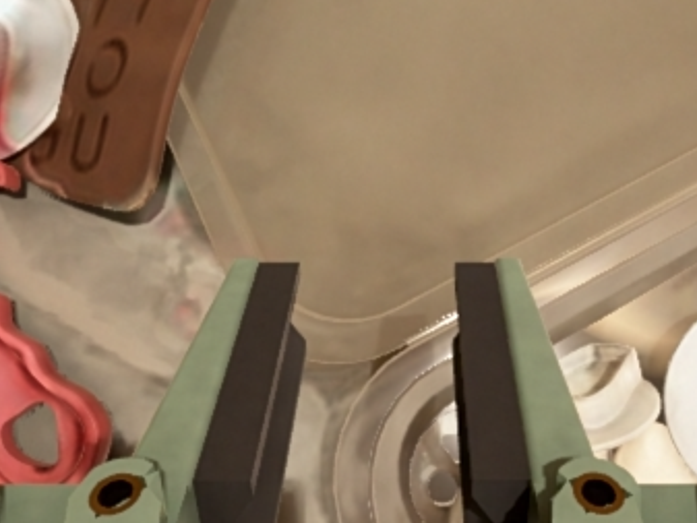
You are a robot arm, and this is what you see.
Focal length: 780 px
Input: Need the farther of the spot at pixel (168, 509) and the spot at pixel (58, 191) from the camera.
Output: The spot at pixel (58, 191).
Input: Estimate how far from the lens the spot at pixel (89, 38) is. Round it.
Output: 0.23 meters.
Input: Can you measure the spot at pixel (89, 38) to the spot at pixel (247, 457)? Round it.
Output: 0.17 meters.
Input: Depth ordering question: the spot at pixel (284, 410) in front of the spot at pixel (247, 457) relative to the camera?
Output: No.
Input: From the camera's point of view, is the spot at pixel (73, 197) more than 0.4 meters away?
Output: No.
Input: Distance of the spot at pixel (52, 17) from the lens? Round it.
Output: 0.24 meters.
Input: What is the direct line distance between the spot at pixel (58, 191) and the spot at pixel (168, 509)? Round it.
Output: 0.15 meters.
